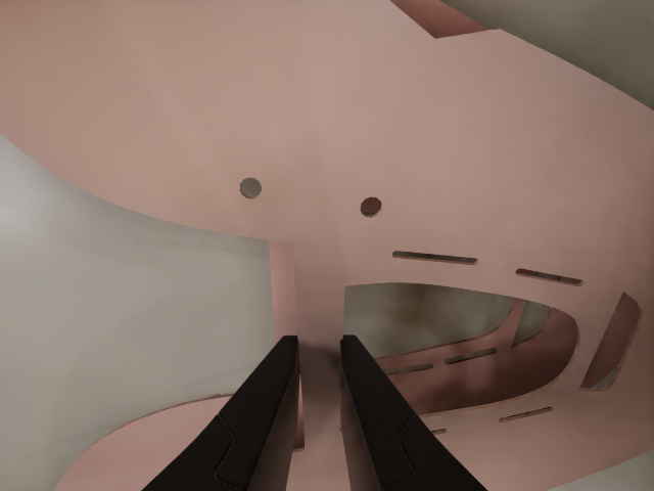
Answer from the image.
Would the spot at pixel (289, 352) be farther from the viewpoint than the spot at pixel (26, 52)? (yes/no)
Yes

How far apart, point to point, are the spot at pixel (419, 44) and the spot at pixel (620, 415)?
~113 millimetres

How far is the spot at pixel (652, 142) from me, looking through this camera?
The camera is 91 millimetres from the spot at pixel (652, 142).

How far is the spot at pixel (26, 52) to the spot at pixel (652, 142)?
Straight line: 120 millimetres.

